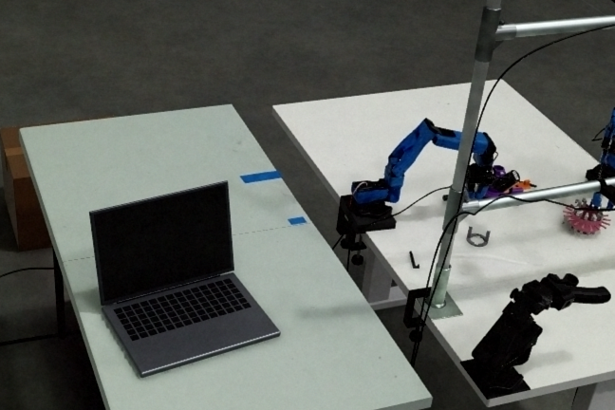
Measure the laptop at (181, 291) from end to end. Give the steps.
Actual span ≈ 34.8 cm
Opposite edges: (153, 197), (202, 359)
Span in pixels = sqrt((202 - 153)^2 + (359 - 197)^2) = 169 px
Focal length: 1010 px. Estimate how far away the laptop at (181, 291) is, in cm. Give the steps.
Depth = focal length * actual span / span in pixels = 1010 * 34.8 / 169 = 208.0 cm
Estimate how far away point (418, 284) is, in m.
2.262
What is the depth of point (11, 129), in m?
3.572
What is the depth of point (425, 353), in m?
3.183
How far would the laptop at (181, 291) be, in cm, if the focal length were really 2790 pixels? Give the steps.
Depth = focal length * actual span / span in pixels = 2790 * 34.8 / 169 = 574.5 cm
